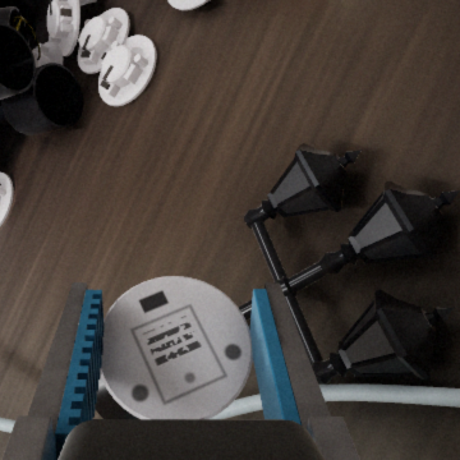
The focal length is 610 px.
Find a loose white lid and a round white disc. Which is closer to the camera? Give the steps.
Loose white lid: at (122, 74), depth ≈ 30.0 cm
Round white disc: at (189, 334), depth ≈ 15.2 cm
Depths: 15.2 < 30.0
Closer: round white disc
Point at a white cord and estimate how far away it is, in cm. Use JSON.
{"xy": [352, 391], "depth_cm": 18.2}
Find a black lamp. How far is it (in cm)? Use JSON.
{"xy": [387, 350], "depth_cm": 17.0}
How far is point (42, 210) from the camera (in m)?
0.33
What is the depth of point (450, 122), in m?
0.20
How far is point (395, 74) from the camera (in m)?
0.22
